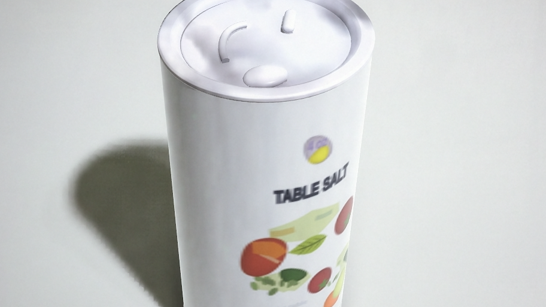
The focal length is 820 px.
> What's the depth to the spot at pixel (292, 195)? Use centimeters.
16 centimeters
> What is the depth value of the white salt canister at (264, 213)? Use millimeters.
163 millimeters
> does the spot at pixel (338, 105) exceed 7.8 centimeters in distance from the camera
Yes
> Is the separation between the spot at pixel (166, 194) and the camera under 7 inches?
No
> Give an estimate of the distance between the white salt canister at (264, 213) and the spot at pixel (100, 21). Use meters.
0.18 meters
